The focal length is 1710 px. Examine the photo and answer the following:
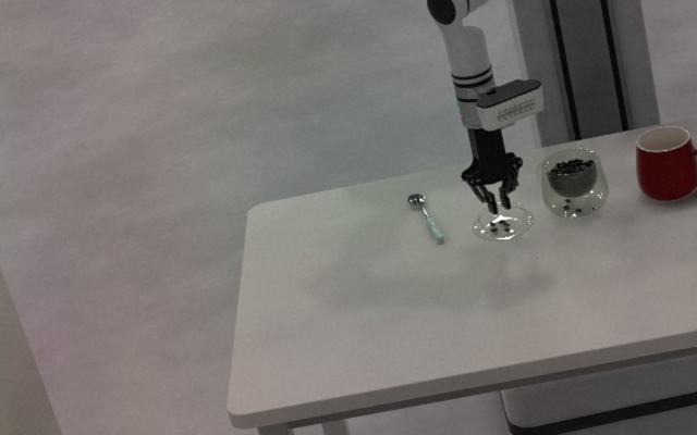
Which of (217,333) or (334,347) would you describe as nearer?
(334,347)

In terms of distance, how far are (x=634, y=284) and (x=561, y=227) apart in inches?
8.17

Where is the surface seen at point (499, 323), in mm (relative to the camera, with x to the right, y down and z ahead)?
(204, 144, 2313)

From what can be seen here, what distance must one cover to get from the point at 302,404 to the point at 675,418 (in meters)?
1.001

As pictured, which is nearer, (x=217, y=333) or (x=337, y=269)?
(x=337, y=269)

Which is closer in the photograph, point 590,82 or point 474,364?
point 474,364

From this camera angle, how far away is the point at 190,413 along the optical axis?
11.986 feet

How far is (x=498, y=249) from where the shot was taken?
248.6 centimetres

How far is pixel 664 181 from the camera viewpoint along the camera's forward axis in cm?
247.0

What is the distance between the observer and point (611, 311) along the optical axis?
2278 mm

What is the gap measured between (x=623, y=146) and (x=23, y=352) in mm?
984

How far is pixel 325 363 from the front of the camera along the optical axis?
232.1 cm

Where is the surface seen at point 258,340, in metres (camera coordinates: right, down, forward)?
(-0.127, 0.174, 2.411)

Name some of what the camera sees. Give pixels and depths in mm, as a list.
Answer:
- red cup (669, 150): 2453 mm
- spoon (439, 236): 2539 mm
- glass (588, 189): 2481 mm

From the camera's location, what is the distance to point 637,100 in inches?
114.42

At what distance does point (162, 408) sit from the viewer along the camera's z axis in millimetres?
3696

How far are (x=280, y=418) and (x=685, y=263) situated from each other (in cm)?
59.3

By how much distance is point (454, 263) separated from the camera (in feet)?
8.132
